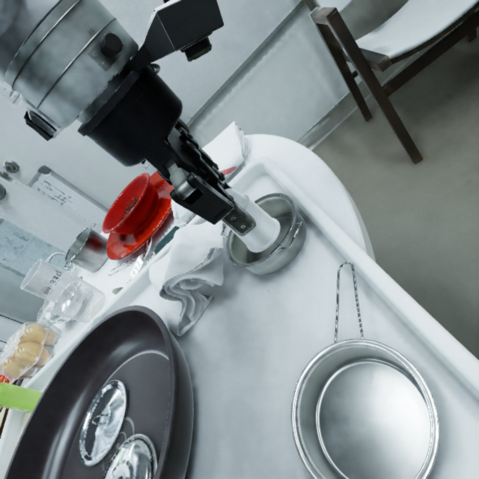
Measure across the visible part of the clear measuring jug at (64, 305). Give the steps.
True size ≈ 9.5 cm
Edge pixels: (49, 291), (84, 322)
Apparent size = √((84 - 49)² + (322 - 291)²) = 47 px
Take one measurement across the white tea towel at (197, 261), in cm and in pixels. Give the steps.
True size ≈ 14.0 cm
Edge pixels: (163, 308), (223, 227)
Apparent size = √((223 - 163)² + (308 - 227)²) = 101 px
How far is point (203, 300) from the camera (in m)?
0.42
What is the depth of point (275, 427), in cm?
27.2
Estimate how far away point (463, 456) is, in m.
0.19
